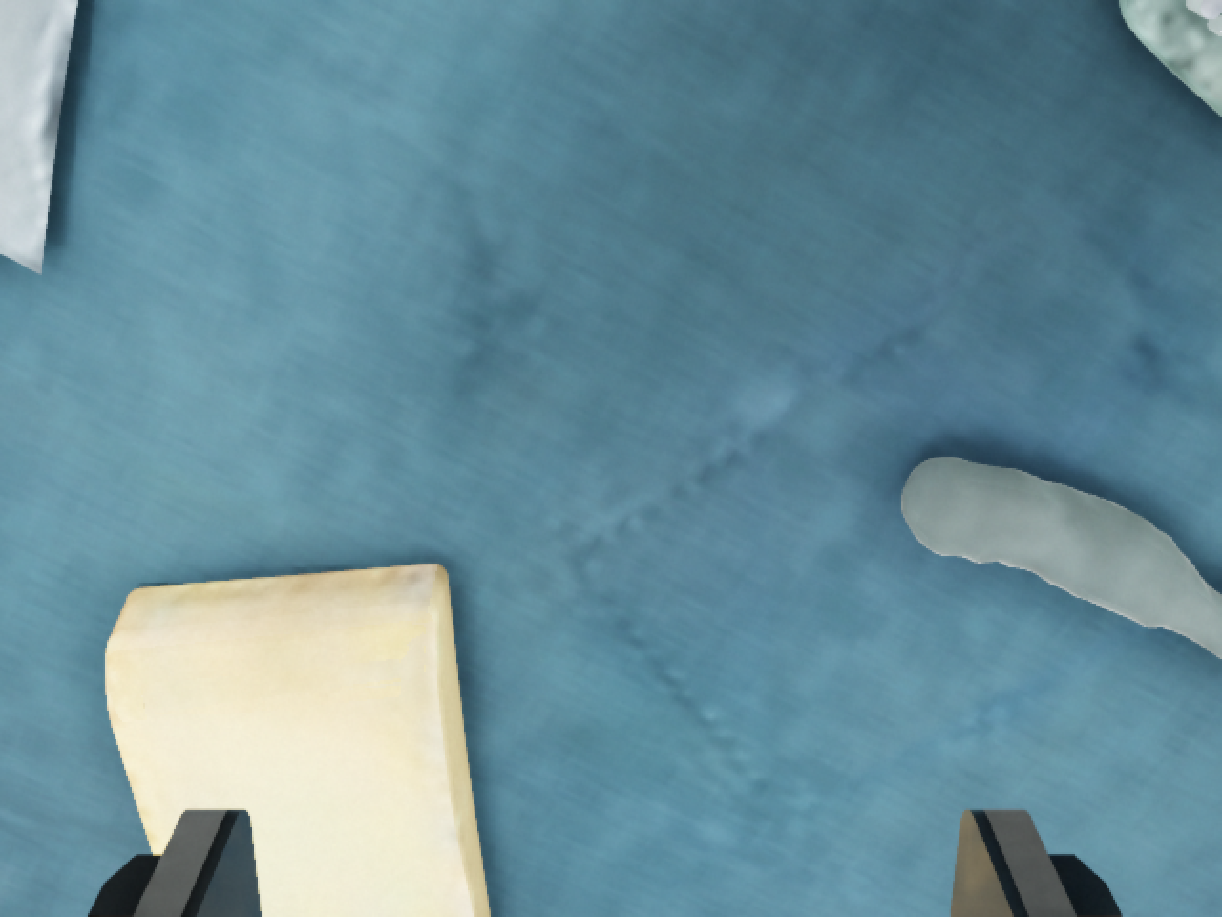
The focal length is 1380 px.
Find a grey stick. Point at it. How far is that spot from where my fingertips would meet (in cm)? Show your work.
Where the fingertips would meet: pixel (605, 840), depth: about 17.3 cm
Grey stick: pixel (1074, 545), depth: about 27.2 cm
Ahead = object depth - fingertip depth = 27.2 - 17.3 = 9.9 cm
Right of the fingertips: about 9.2 cm
Down from the fingertips: about -3.1 cm
Total distance = sqrt(ahead^2 + right^2 + down^2) = sqrt(9.9^2 + 9.2^2 + (-3.1)^2) = 13.9 cm
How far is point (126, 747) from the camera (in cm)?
28.5
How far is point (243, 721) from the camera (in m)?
0.282
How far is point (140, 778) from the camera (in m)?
0.288
